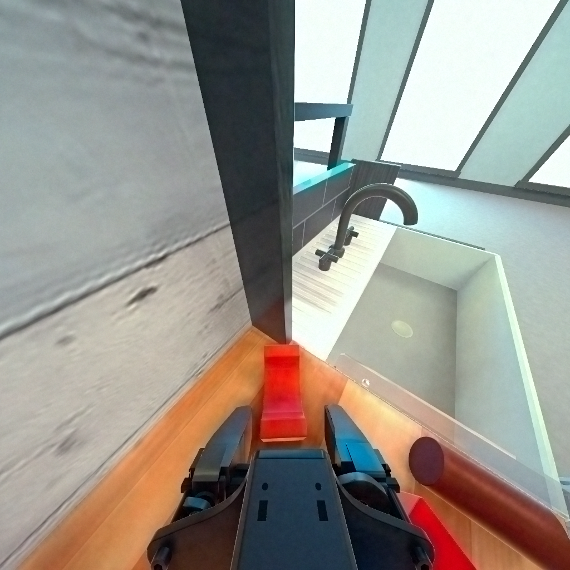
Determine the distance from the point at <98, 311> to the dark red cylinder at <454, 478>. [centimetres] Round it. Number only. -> 20
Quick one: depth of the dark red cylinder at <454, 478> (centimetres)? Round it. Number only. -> 10
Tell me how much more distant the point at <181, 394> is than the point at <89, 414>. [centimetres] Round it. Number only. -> 6
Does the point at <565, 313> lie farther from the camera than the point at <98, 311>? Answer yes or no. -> yes
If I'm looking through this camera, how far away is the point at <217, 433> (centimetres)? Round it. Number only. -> 10
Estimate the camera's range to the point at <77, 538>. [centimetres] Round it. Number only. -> 10
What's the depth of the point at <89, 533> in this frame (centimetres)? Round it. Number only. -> 10
